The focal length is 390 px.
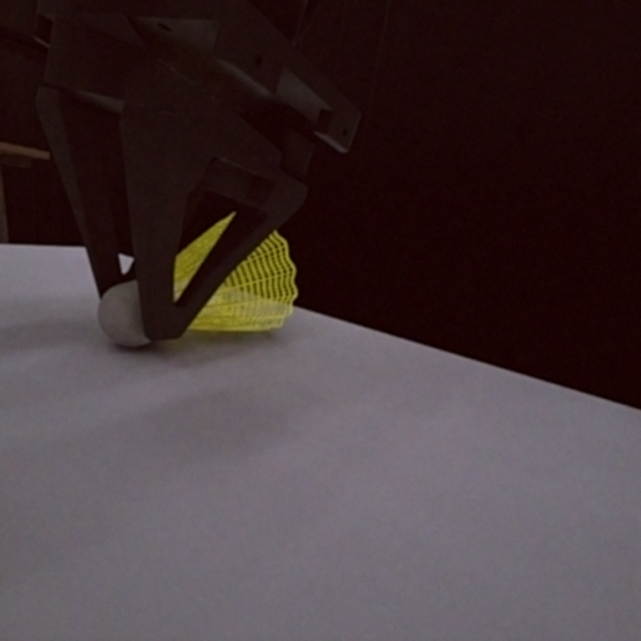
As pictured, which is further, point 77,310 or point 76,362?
point 77,310

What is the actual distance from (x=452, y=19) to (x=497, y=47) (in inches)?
6.73

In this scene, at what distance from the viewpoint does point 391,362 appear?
0.619ft

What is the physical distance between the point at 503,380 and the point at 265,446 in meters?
0.134

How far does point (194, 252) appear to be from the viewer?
171mm

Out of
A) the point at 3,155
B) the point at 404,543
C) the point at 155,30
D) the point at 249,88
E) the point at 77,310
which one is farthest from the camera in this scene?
the point at 3,155

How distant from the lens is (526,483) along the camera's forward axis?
106 millimetres

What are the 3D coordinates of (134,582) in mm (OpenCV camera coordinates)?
(-29, 41, 62)

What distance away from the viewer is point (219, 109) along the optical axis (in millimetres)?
108

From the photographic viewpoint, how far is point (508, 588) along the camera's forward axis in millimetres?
72

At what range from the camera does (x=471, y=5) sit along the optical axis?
3.505ft

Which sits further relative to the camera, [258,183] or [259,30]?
[258,183]

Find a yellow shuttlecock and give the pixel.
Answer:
(223,325)

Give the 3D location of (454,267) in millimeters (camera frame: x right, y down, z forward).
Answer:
(387, -153, 1130)

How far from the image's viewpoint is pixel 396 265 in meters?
1.249

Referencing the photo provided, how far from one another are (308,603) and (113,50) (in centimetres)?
14.6

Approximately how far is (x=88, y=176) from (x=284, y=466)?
120mm

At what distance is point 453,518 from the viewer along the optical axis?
8.8cm
